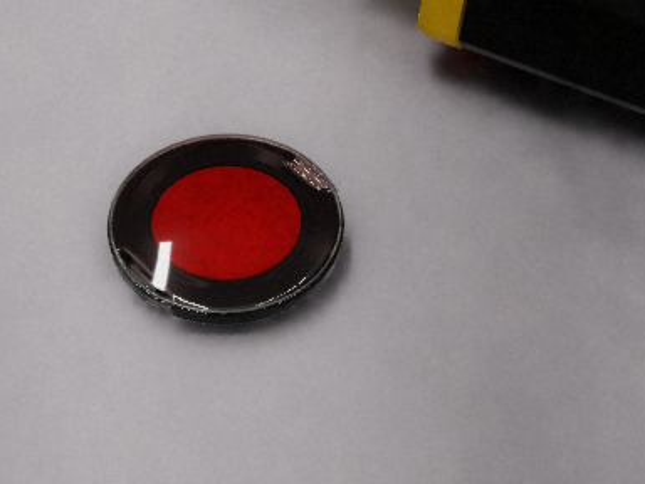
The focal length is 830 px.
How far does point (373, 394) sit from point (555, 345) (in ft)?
0.161

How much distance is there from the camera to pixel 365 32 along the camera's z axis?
28.8cm

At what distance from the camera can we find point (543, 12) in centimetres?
23.7

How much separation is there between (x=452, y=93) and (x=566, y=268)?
0.074 metres

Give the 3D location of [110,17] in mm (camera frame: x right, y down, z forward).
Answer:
(-73, -77, 285)

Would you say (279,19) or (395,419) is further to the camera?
(279,19)

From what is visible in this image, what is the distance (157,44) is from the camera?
0.277 m

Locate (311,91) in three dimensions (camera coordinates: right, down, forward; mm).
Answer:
(-3, -48, 267)

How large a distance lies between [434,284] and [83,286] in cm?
9.2

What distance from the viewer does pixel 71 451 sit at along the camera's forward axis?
186 mm

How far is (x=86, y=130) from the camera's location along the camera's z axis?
250mm

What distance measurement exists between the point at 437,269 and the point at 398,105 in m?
0.066

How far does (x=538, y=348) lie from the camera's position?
0.690 feet

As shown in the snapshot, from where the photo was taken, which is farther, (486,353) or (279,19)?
(279,19)

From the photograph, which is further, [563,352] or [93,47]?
[93,47]

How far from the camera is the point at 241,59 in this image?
0.902 feet

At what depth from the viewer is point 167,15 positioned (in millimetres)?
287

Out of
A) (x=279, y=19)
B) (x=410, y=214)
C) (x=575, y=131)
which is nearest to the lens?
(x=410, y=214)

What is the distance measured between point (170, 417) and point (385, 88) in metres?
0.131

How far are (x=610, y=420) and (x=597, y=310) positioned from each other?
32 millimetres

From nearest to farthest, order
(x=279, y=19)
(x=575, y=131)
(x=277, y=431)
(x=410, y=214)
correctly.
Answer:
(x=277, y=431), (x=410, y=214), (x=575, y=131), (x=279, y=19)

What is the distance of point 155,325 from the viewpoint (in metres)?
0.208

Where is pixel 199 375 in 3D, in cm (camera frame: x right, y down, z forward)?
(-3.0, 3.2, 20.0)
